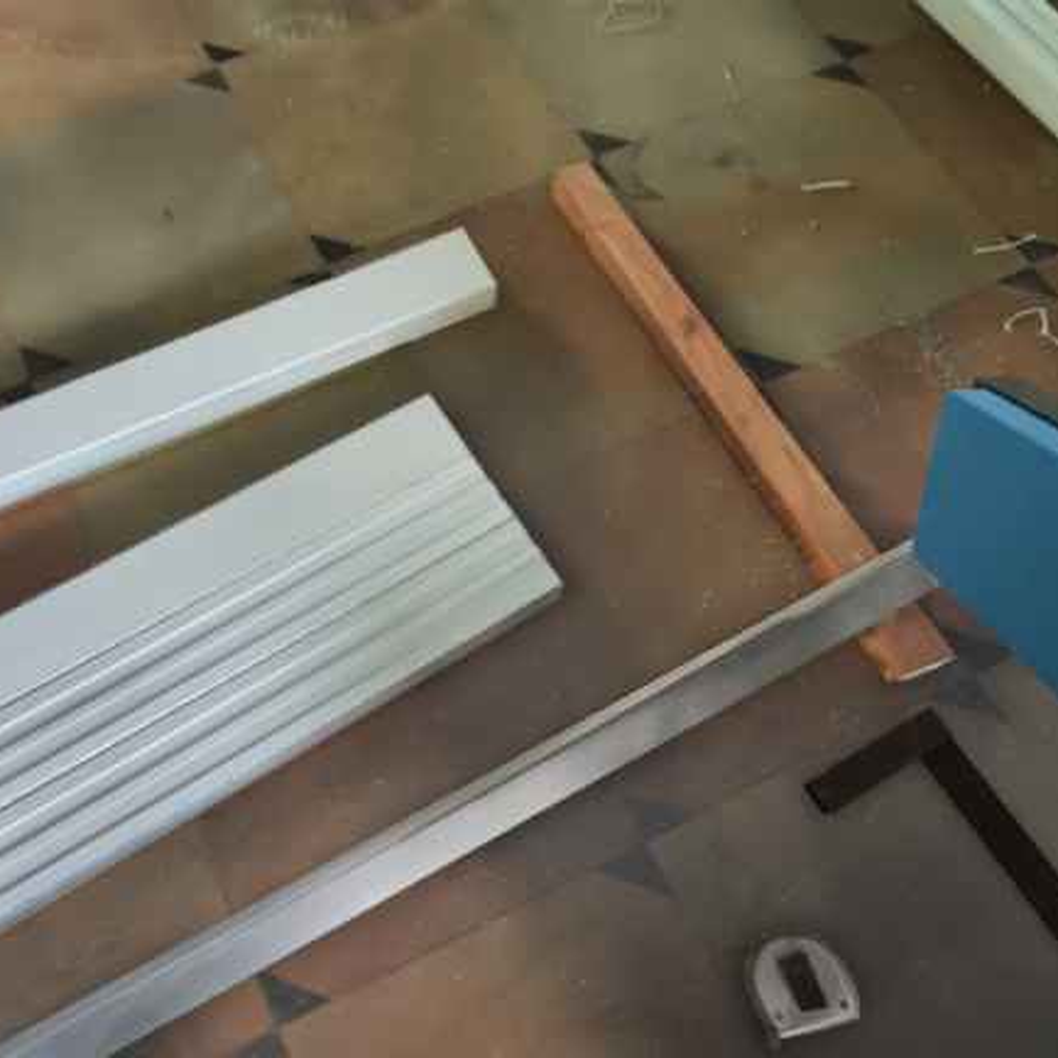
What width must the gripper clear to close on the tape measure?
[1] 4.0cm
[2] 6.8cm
2
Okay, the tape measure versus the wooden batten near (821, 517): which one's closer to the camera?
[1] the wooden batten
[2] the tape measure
2
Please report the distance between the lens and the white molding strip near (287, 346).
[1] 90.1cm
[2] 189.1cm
1
